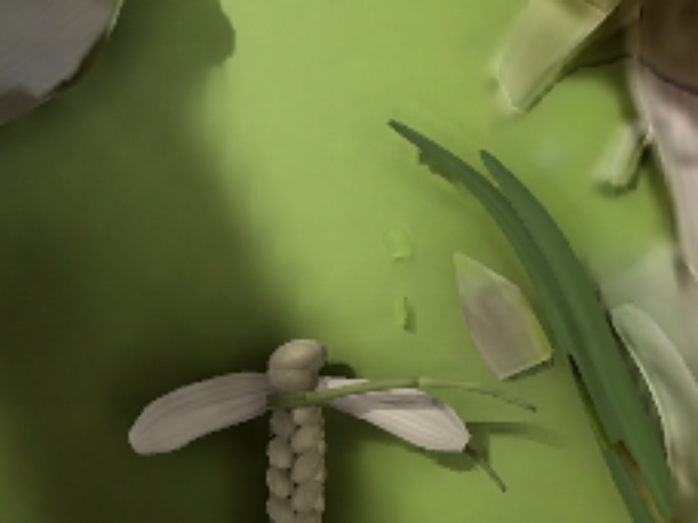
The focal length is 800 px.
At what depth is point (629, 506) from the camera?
5.44 inches

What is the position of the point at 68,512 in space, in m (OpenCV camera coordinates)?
(-0.052, 0.047, 0.154)

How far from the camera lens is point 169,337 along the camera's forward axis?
15.6cm

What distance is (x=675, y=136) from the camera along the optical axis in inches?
5.80

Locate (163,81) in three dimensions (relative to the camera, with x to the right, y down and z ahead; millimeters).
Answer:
(-36, -36, 163)

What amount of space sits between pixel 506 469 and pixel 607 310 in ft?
0.114

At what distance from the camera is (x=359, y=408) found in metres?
0.140

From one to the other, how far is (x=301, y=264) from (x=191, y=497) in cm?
4.8

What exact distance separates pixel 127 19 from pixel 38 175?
36 mm

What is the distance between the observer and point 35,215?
16.3 cm

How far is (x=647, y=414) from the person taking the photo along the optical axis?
0.466 feet

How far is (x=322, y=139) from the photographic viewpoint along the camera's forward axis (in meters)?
0.157

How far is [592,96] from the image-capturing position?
0.151 meters
